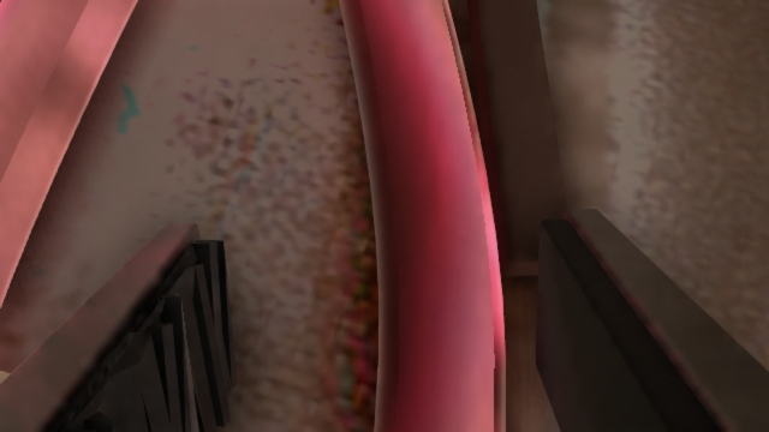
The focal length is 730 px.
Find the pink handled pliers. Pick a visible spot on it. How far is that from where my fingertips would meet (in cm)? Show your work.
Where the fingertips would meet: at (383, 298), depth ≈ 8.6 cm
Pink handled pliers: at (457, 382), depth ≈ 8.2 cm
Forward = object depth - fingertip depth = 8.2 - 8.6 = -0.4 cm
Right of the fingertips ≈ 0.8 cm
Down from the fingertips ≈ 0.9 cm
Straight-line distance = √(forward² + right² + down²) = √((-0.4)² + 0.8² + 0.9²) = 1.3 cm
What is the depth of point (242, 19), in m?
0.12
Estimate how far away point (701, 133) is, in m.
0.11
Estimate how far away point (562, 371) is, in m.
0.07
